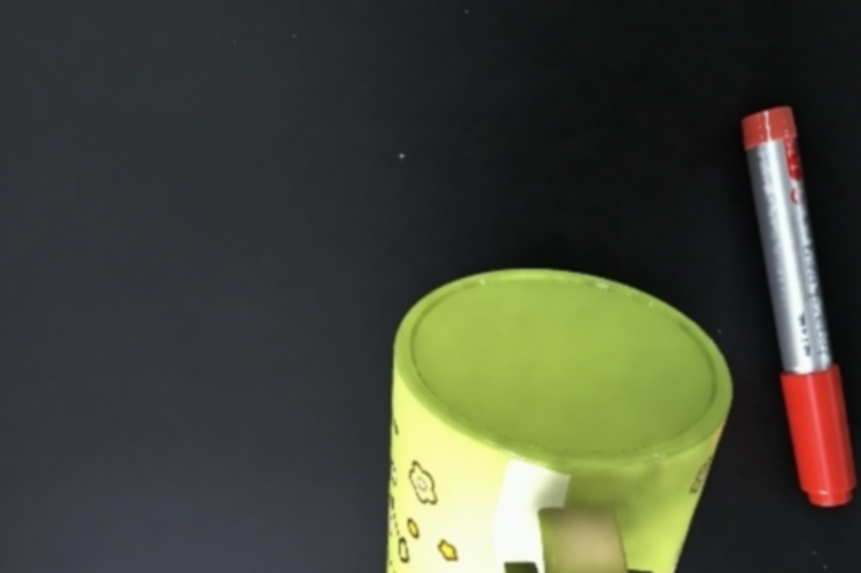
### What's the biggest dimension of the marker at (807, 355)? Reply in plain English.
About 0.090 m.

